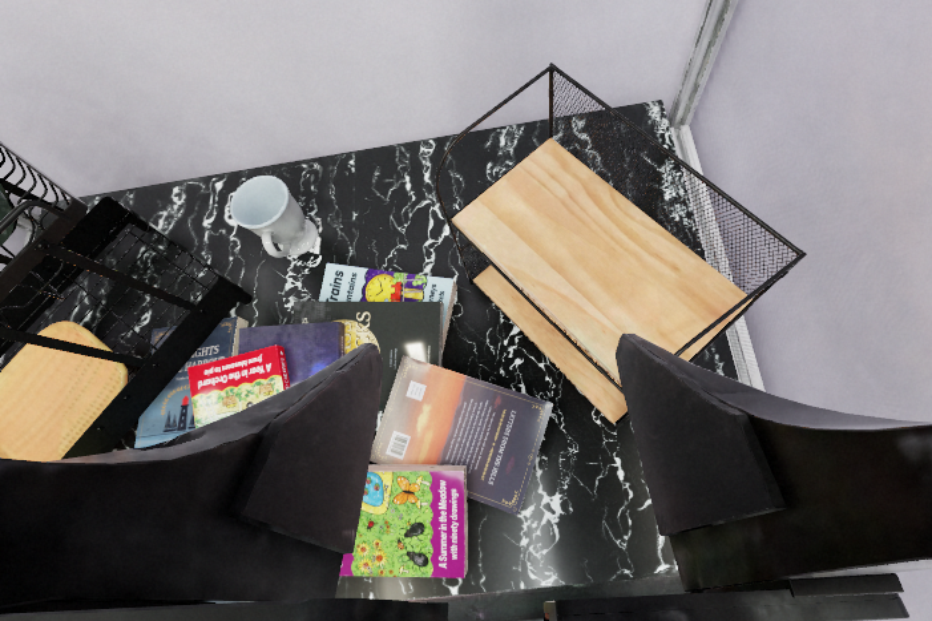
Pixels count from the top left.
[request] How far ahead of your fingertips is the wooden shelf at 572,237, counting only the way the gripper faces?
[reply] 25.3 centimetres
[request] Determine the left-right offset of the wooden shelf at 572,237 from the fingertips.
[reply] right: 8.2 centimetres
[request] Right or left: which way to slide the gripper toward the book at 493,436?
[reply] left
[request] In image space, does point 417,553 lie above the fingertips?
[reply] no
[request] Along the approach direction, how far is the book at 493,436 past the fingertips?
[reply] 10.6 centimetres
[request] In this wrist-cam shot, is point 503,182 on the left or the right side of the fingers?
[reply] right
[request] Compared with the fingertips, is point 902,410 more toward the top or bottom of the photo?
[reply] bottom
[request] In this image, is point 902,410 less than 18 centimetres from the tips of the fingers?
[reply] no
